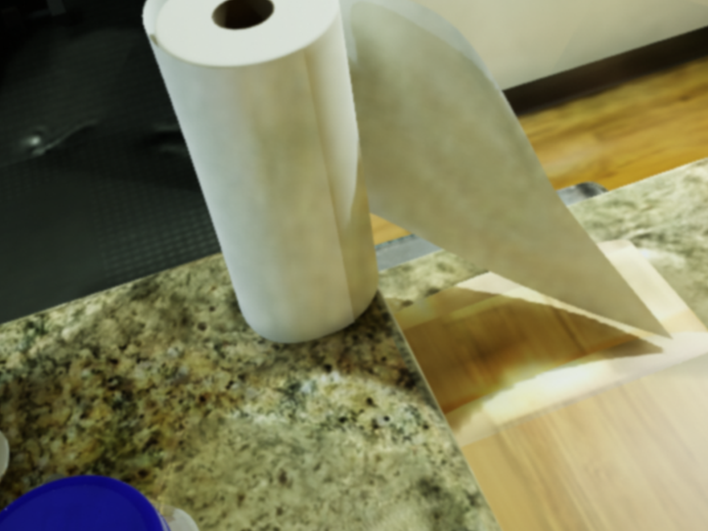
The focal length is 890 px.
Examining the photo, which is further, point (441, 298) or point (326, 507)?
point (441, 298)

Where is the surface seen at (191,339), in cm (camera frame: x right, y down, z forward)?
(-14.4, 6.6, 78.9)

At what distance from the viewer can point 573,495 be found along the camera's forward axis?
0.734 m

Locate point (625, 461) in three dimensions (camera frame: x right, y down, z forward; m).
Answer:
(0.233, 0.168, 0.750)

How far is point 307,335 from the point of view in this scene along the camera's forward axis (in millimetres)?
766

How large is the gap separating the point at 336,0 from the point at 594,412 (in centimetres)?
42.3

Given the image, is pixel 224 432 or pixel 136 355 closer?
pixel 224 432

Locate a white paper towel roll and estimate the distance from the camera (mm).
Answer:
(421, 115), 740 mm

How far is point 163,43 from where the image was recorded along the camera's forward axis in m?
0.598

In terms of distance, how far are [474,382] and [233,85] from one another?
0.383 metres

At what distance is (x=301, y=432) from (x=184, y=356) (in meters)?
0.136

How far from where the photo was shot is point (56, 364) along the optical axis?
2.584ft

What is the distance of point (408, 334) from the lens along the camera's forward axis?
2.865 ft

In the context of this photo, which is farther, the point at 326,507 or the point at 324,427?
the point at 324,427

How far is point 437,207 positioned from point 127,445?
13.77 inches

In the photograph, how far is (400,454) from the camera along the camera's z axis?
0.684 meters

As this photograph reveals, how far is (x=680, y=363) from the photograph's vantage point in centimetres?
81.1

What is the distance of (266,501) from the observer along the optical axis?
0.670 meters
